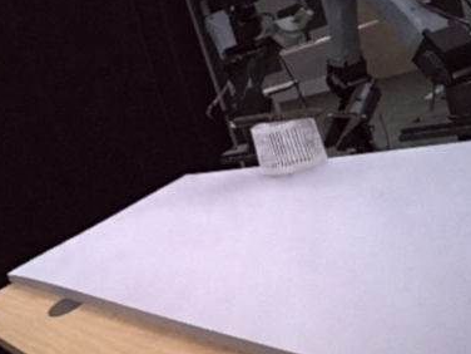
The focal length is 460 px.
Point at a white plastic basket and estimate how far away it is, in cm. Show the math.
Location: (263, 128)
Opposite edges: (256, 152), (320, 138)
Apparent span = √((320 - 256)² + (152 - 138)²) = 66 px
True span ≈ 13.6 cm
Distance from the camera = focal length × true span / apparent span = 460 × 13.6 / 66 = 94.8 cm
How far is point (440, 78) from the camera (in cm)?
74.3
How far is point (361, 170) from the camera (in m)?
0.731
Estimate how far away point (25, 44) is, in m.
1.713
